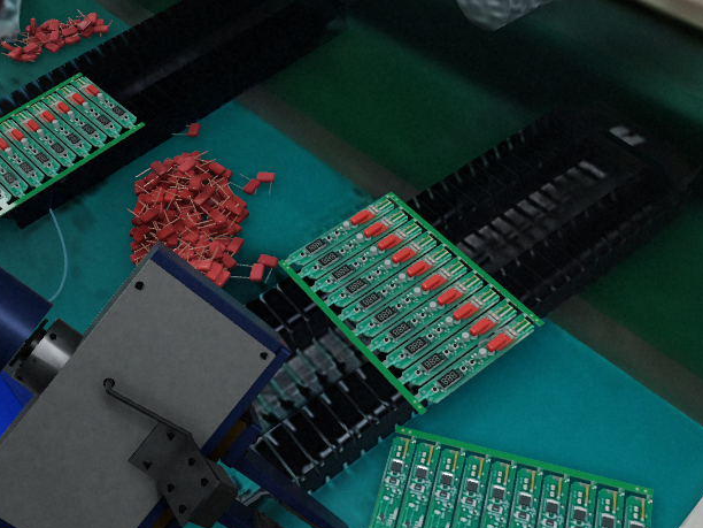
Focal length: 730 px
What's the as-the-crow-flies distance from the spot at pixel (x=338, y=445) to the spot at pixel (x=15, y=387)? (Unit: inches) They're about 25.6 in apart.
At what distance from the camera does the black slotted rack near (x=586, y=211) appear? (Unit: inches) I'd say 23.4 in.
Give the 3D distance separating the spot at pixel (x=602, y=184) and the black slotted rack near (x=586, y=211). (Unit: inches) I'd say 2.3 in.
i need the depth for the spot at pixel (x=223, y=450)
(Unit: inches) Somewhere near 14.2 in.
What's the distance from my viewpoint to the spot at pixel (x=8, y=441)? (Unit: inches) It's about 12.9 in away.
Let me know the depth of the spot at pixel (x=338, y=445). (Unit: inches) Somewhere near 18.8 in.
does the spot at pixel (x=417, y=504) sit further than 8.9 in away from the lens Yep.
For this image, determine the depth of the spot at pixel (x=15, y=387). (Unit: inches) Close to 37.4 in.
